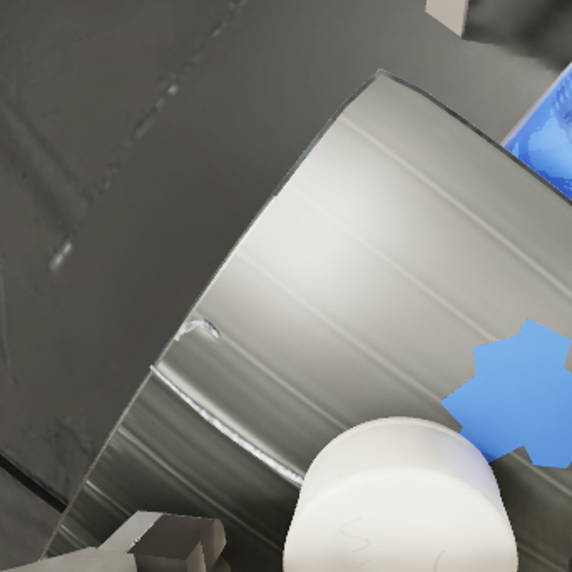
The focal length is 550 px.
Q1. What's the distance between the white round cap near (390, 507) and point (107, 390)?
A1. about 238mm

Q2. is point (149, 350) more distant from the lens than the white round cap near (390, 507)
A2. yes

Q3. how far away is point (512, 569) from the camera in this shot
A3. about 75mm

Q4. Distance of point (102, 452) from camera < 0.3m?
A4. yes

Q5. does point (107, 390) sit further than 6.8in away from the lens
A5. yes

